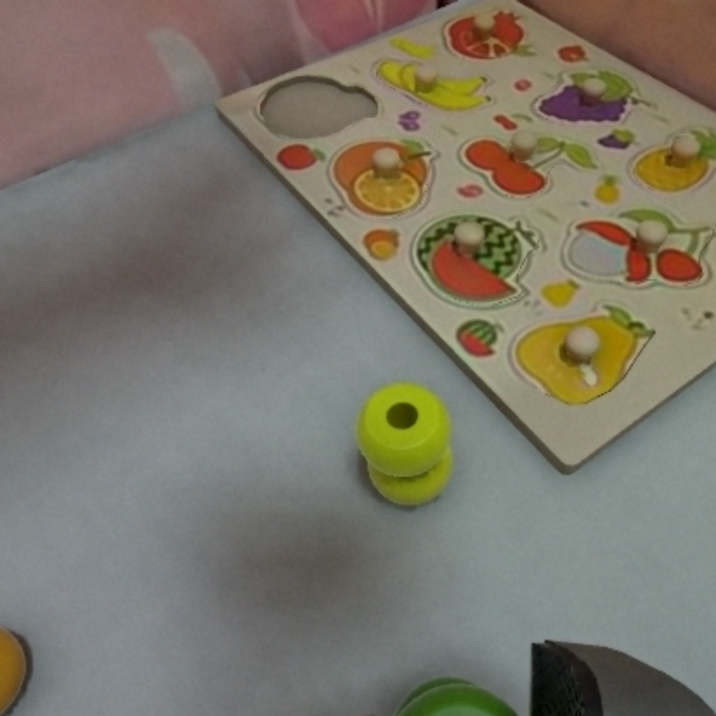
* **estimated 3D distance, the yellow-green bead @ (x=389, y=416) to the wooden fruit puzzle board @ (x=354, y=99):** 247 mm.
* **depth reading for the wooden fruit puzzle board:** 344 mm.
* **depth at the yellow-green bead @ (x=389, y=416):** 190 mm.
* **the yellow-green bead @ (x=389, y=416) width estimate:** 31 mm.
